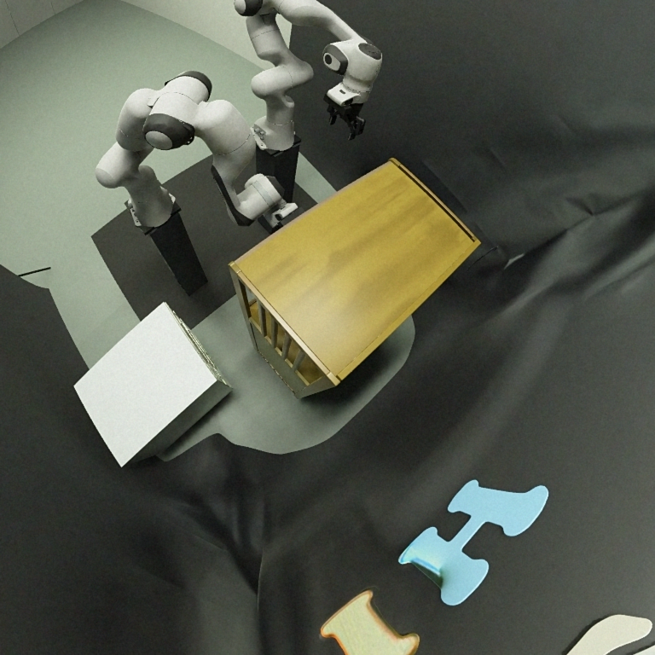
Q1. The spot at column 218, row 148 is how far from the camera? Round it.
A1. 0.6 m

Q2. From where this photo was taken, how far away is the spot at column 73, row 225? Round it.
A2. 1.7 m

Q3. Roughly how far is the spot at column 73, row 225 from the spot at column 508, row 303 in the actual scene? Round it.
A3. 2.7 m

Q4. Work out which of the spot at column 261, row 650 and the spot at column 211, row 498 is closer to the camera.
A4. the spot at column 261, row 650

